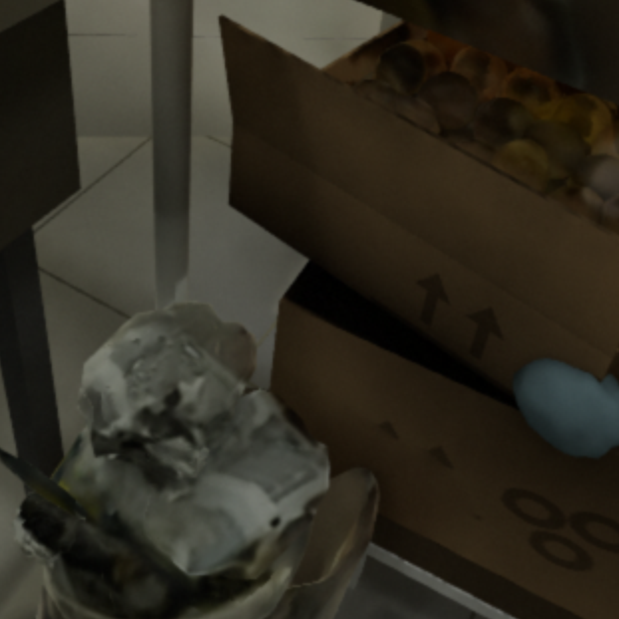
Could you tell me how far apart the surface at (542, 12) and the crumpled rubbish wrappers at (170, 546) really are?
Answer:
0.55 m
Depth to the surface at (532, 582), please.
Answer:
1.00 m
How far is the surface at (0, 295) from where the picture was taken?
Answer:
0.85 m
What distance is the surface at (301, 180) from the camera at?
Answer:
0.86 m
